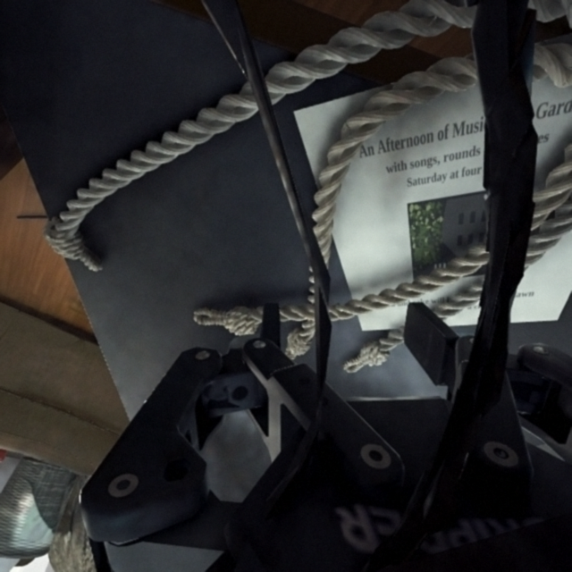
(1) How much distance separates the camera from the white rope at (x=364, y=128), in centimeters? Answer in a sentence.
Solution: The white rope at (x=364, y=128) lies at roughly 13.6 cm from the camera.
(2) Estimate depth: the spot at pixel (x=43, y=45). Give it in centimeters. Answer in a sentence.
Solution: The camera sees the spot at pixel (x=43, y=45) at a depth of 13.6 cm.
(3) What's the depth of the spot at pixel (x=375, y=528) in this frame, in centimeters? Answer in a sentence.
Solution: Looking through the camera, the spot at pixel (x=375, y=528) is about 6.2 cm away.
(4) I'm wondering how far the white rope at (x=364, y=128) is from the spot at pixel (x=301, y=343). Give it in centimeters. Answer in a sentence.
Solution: The white rope at (x=364, y=128) lies at a distance from the spot at pixel (x=301, y=343) of about 18.0 cm.
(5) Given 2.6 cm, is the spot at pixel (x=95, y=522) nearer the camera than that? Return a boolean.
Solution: false
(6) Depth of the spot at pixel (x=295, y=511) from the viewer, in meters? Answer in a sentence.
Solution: The spot at pixel (x=295, y=511) is at a depth of 0.065 m.
